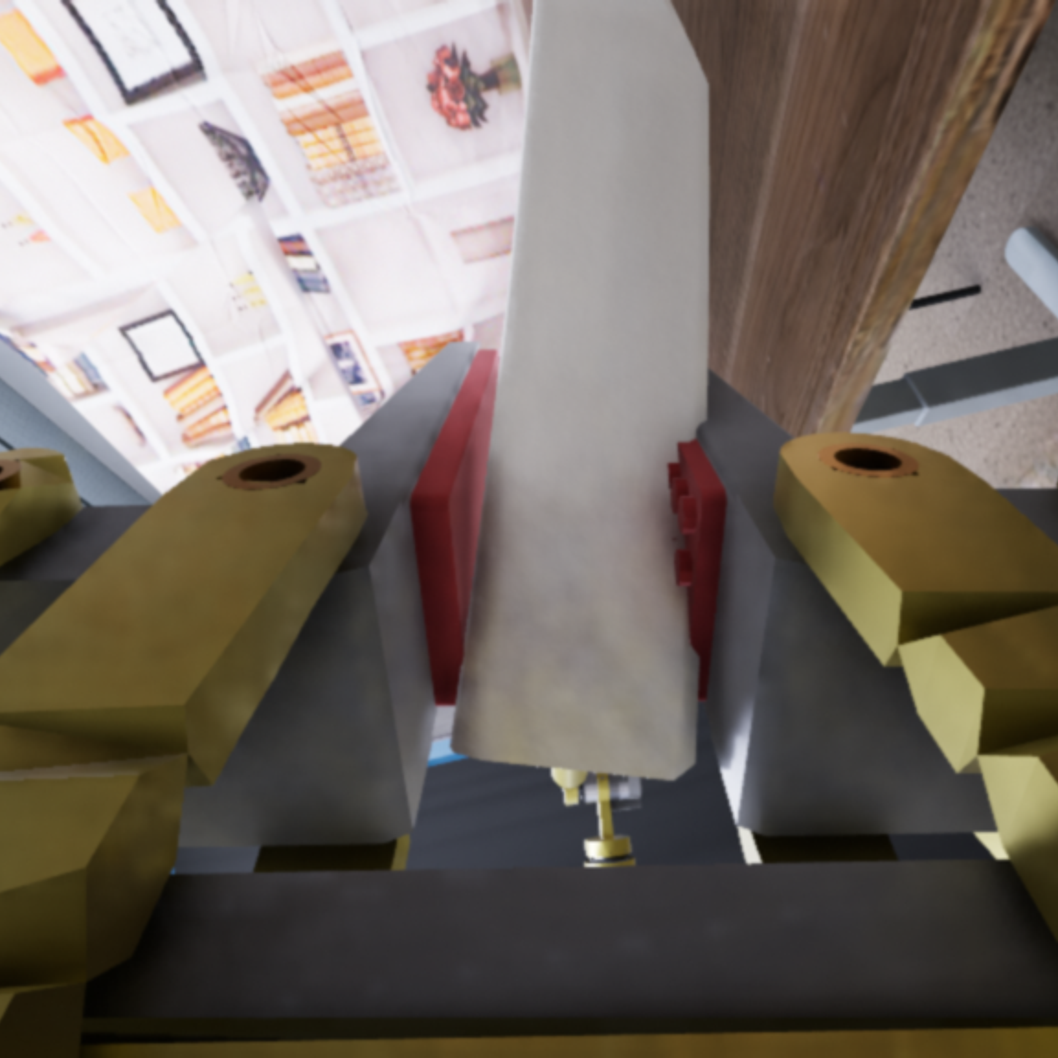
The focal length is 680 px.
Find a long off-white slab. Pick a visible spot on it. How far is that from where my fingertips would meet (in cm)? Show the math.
Where the fingertips would meet: pixel (562, 419), depth ~ 10.5 cm
Long off-white slab: pixel (535, 654), depth ~ 5.9 cm
Ahead = object depth - fingertip depth = 5.9 - 10.5 = -4.6 cm
Right of the fingertips ~ -0.3 cm
Down from the fingertips ~ 2.8 cm
Distance = sqrt(ahead**2 + right**2 + down**2) = sqrt((-4.6)**2 + (-0.3)**2 + 2.8**2) = 5.4 cm
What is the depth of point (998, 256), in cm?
136.1
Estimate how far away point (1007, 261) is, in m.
1.30
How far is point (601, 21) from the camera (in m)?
0.08
